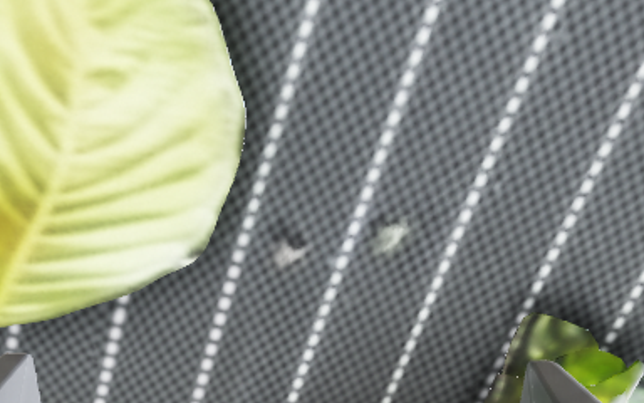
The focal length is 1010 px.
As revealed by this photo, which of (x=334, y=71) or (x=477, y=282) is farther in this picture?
(x=477, y=282)

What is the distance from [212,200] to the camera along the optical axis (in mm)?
189

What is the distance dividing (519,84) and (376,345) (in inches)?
2.54

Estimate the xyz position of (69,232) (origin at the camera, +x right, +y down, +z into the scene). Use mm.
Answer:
(-48, 6, 192)

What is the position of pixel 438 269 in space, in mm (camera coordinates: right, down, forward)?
(23, 14, 203)

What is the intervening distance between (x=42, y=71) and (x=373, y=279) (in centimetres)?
7.5

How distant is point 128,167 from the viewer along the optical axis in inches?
7.30

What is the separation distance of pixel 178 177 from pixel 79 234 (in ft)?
0.08

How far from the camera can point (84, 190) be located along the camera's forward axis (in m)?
0.19

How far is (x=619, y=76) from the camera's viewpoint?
181mm

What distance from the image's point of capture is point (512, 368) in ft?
0.69

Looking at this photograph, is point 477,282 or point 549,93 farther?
point 477,282

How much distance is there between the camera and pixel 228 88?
17.6 cm

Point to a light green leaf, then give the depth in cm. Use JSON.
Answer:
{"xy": [51, 165], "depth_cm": 18.5}

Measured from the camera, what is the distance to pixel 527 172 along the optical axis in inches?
7.52

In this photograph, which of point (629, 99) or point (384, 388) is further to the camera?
point (384, 388)

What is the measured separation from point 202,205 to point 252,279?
0.02 m

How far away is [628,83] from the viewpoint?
0.595 ft
